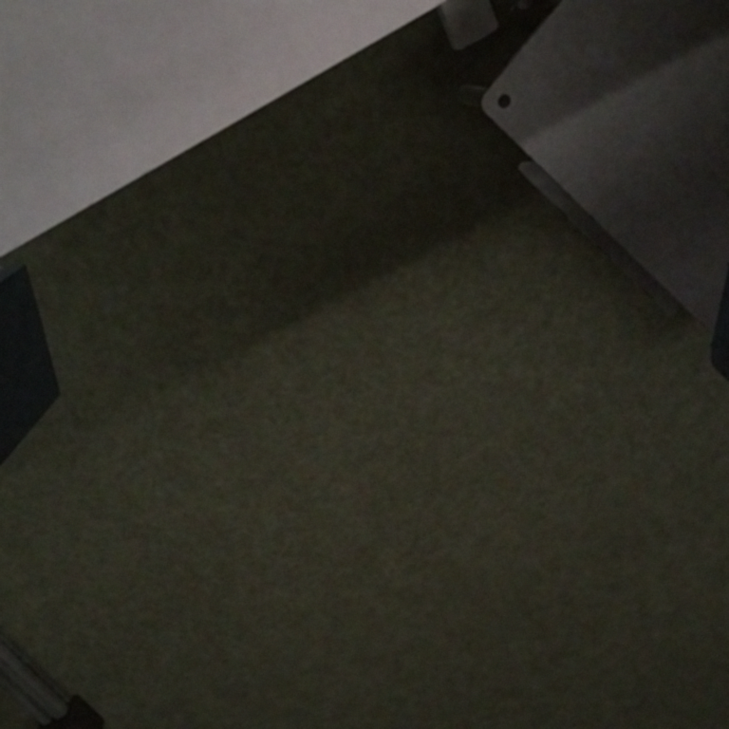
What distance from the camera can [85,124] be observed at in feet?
1.121

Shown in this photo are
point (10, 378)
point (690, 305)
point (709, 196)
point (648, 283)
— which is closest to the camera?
point (10, 378)

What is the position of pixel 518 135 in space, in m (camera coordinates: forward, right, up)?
(0.671, 0.152, 0.225)

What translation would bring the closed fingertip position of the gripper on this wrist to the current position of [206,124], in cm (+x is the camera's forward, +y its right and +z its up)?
(25.2, -8.2, 11.6)

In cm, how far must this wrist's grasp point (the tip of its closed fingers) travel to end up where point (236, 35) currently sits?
29.0

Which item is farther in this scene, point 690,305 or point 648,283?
point 648,283

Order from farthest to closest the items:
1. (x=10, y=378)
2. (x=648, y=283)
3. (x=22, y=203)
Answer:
1. (x=648, y=283)
2. (x=22, y=203)
3. (x=10, y=378)

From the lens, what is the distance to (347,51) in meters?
0.342

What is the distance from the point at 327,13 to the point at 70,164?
150 mm

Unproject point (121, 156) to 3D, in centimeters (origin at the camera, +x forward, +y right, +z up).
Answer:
(34.9, -12.5, 10.7)

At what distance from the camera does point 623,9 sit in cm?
63.5

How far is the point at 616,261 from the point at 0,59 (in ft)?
2.517

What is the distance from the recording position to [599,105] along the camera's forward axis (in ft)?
2.193

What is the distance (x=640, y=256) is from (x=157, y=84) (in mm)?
566

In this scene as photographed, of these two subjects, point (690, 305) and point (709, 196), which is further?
point (690, 305)

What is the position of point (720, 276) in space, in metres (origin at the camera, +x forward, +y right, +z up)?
(0.758, 0.396, 0.098)

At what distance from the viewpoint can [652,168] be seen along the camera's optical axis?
700mm

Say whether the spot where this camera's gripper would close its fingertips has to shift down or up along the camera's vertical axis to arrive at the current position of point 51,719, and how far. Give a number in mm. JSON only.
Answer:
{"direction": "down", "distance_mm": 651}

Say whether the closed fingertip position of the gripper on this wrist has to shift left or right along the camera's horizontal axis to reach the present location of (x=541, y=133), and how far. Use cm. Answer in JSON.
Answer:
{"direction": "right", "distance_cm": 17.3}

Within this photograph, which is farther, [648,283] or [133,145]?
[648,283]

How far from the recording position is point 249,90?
344mm

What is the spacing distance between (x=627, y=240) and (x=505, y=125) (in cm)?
18.6

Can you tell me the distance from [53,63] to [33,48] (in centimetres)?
1.0

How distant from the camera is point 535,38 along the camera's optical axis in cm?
63.7

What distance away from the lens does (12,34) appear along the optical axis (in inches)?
12.69

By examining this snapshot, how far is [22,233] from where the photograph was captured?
35.9cm
